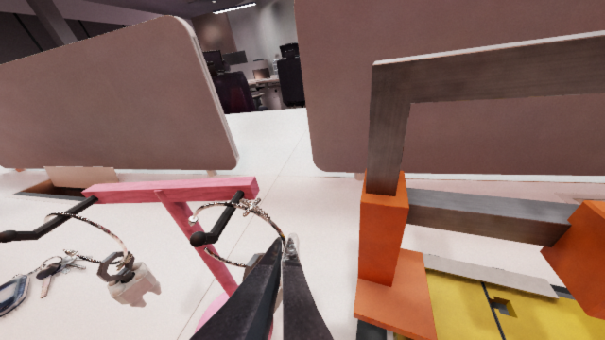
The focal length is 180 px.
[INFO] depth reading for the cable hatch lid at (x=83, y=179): 61.1cm
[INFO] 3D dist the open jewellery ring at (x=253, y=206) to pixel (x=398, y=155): 7.4cm
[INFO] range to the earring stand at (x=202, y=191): 11.7cm
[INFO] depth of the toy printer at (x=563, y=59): 5.5cm
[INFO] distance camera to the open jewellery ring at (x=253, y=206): 8.6cm
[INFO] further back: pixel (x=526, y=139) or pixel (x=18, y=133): Pixel (x=18, y=133)
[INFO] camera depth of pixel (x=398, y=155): 8.8cm
